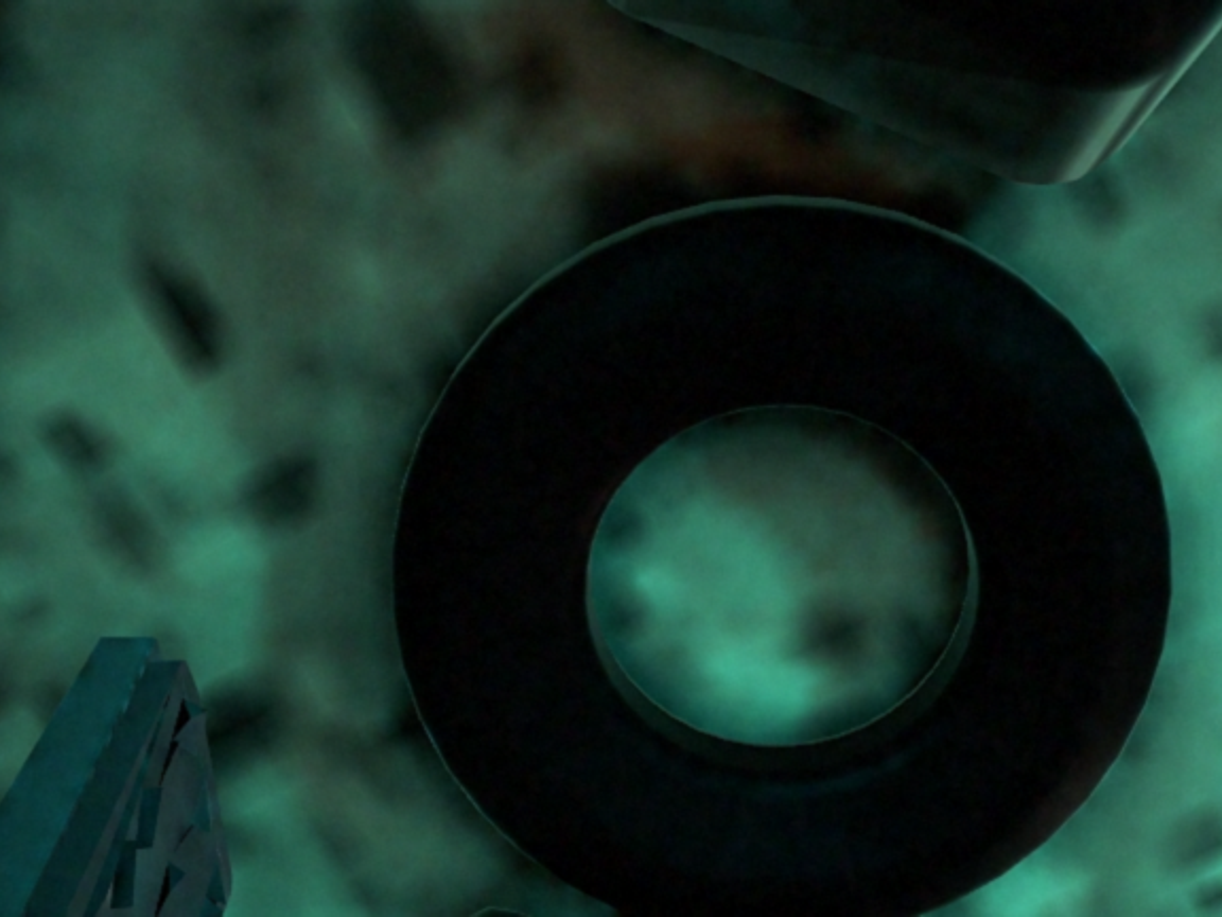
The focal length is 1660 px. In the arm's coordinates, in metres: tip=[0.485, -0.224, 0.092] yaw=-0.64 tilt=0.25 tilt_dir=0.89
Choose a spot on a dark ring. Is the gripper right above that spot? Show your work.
Dark ring: pixel (1036, 714)
Where the gripper would land: (782, 600)
Offset right in the image ~ 0.019 m
Offset up in the image ~ -0.005 m
Image right, in the arm's axes = (cos(yaw), sin(yaw)) = (cos(-0.64), sin(-0.64)) = (0.802, -0.597)
Image up, in the arm's axes = (-sin(yaw), cos(yaw)) = (0.597, 0.802)
Move = offset right * image right + offset up * image up = 0.019 * (0.802, -0.597) + (-0.005) * (0.597, 0.802) = (0.012, -0.015) m
Target = tip + move = (0.485, -0.224) + (0.012, -0.015) = (0.497, -0.239) m
Distance to move = sqrt(0.012**2 + (-0.015)**2) = 0.019 m
Lined up (within 0.02 m)? 0.019 < 0.02, so yes
